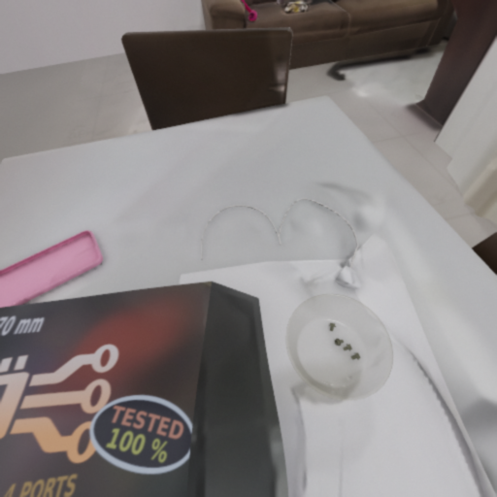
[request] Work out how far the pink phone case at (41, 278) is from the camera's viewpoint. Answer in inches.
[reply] 15.8 inches.
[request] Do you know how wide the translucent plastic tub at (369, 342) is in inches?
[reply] 3.8 inches.
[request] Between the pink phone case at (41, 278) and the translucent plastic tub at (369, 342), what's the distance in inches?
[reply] 18.2 inches.
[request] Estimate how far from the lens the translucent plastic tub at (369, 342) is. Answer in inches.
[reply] 10.4 inches.
